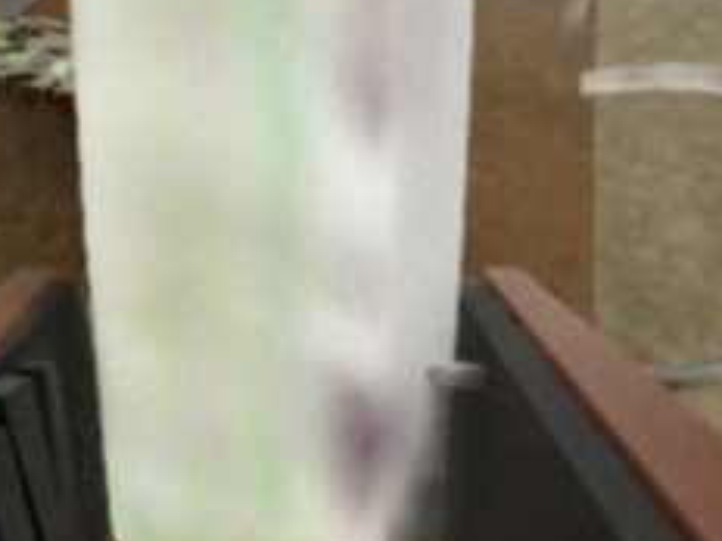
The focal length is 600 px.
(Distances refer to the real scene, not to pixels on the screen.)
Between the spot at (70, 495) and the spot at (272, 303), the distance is 24 mm.
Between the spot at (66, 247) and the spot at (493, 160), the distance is 213 mm.
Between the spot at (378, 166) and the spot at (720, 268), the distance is 1015 mm.
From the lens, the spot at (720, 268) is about 924 mm away.
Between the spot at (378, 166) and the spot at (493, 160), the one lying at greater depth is the spot at (493, 160).
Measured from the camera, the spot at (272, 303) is 41 mm away.
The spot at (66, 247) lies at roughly 267 mm from the camera.
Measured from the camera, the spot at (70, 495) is 45 mm away.
